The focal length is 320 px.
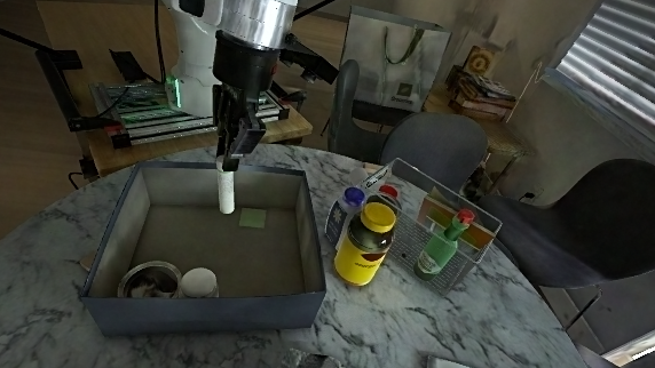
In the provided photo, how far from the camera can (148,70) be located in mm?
1088

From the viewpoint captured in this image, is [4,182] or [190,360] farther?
[4,182]

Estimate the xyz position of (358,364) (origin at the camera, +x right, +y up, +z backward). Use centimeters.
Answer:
(4.8, -28.3, -50.2)

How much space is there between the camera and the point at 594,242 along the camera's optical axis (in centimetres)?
130.9

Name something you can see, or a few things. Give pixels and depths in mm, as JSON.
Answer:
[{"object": "tote bag", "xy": [405, 77], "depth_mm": 1763}, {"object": "book", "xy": [467, 110], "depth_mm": 2001}]

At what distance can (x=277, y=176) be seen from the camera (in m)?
0.646

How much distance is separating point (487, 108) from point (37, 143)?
8.475ft

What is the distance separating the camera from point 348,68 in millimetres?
1281

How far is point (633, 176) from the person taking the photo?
125.1cm

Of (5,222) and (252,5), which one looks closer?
(252,5)

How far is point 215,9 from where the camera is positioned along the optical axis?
341 millimetres

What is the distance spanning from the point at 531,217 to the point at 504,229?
0.217 metres

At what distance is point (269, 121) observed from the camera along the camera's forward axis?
40.33 inches

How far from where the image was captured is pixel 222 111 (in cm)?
42.9

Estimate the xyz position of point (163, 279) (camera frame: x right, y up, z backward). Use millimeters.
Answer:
(-262, -152, -500)

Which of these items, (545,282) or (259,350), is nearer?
(259,350)

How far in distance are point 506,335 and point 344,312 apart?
310 millimetres

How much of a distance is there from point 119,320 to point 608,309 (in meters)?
1.808
